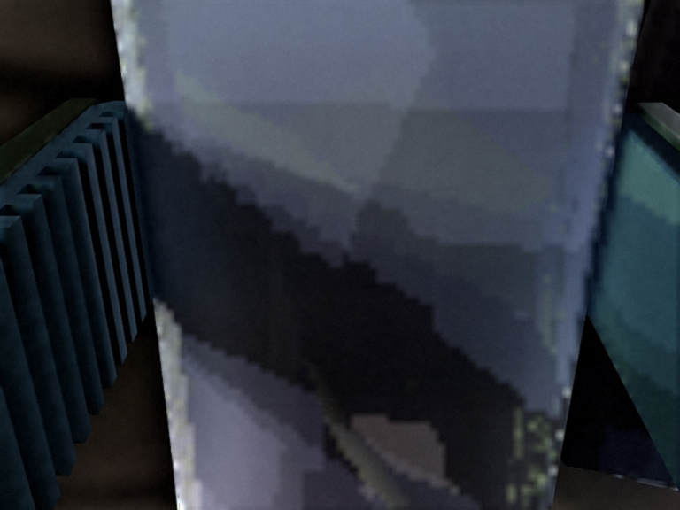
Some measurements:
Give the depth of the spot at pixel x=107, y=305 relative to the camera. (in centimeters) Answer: 7.3 cm
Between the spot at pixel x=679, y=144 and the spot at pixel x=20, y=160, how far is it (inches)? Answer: 2.4 in
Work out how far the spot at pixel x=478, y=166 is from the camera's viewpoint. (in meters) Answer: 0.074 m
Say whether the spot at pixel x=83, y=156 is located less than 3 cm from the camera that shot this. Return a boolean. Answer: false
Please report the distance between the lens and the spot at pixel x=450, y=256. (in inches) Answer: 3.1 in
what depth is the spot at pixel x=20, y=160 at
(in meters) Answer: 0.063 m
